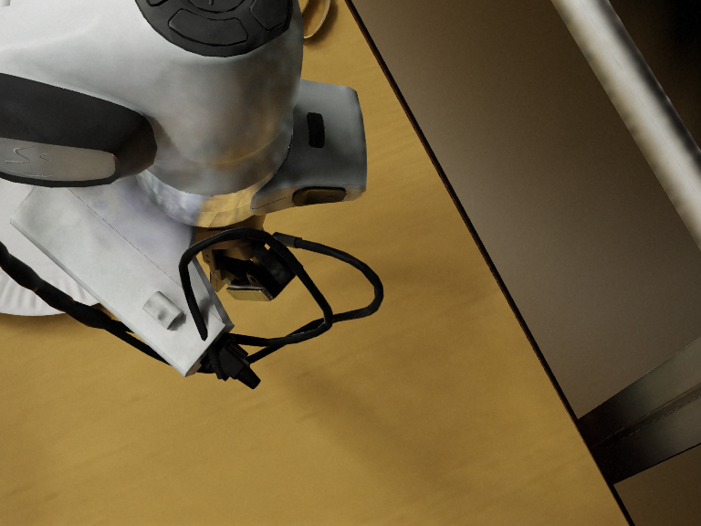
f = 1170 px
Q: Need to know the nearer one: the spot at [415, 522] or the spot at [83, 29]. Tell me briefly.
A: The spot at [83, 29] is the nearer one.
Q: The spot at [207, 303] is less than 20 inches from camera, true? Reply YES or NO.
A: NO
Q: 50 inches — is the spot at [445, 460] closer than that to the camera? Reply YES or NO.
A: YES
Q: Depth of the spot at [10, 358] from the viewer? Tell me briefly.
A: I'd estimate 34.3 inches.
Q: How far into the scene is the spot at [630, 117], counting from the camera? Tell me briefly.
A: I'd say 32.4 inches.
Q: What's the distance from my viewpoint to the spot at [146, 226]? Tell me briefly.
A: Depth: 25.1 inches.
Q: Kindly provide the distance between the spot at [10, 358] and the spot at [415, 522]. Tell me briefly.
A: Around 12.8 inches.
